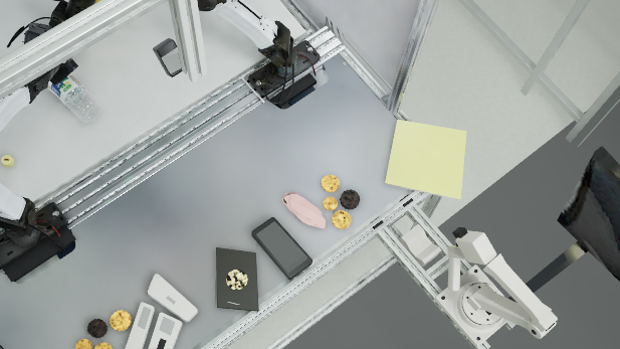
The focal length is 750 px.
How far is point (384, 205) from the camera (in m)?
1.929
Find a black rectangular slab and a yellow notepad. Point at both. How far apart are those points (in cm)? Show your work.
Black rectangular slab: pixel (280, 250), depth ≈ 184.7 cm
Yellow notepad: pixel (419, 164), depth ≈ 196.1 cm
Difference across the image ≈ 42.4 cm
Depth difference = 196.1 − 184.7 = 11.4 cm
Straight-line distance = √(difference across the image² + depth difference²) = √(42.4² + 11.4²) = 43.9 cm
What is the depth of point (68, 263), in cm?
182.5
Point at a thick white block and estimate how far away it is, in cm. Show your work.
Position in the image: (166, 292)
Edges: (150, 282), (191, 318)
Size in the image = √((191 − 150)² + (318 − 282)²) = 55 px
True size ≈ 13.5 cm
Depth = focal length × true size ÷ size in the image = 750 × 13.5 ÷ 55 = 184.1 cm
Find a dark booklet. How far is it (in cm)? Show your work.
Position in the image: (232, 272)
Edges: (236, 250), (238, 309)
Size in the image = √((238 − 236)² + (309 − 250)²) = 59 px
True size ≈ 15.0 cm
Depth = focal length × true size ÷ size in the image = 750 × 15.0 ÷ 59 = 190.7 cm
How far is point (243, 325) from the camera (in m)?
1.816
